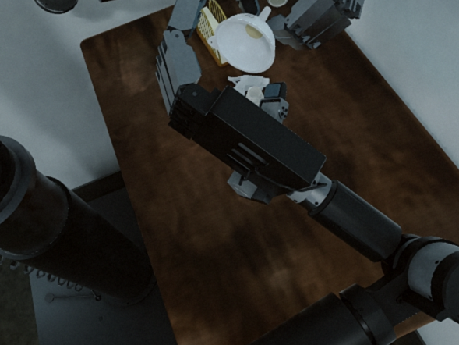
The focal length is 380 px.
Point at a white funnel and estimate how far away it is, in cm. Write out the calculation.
Location: (256, 55)
Endpoints: (236, 14), (252, 72)
Size in pixels = √((252 − 236)² + (72 − 14)²) = 60 px
Physical size ≈ 8.0 cm
Distance from the camera = focal length × physical size ÷ size in pixels = 380 × 8.0 ÷ 60 = 50.7 cm
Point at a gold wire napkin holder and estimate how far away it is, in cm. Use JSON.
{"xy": [203, 38], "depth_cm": 93.1}
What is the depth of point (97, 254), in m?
0.77
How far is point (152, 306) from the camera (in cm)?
109.3
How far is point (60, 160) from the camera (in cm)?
142.5
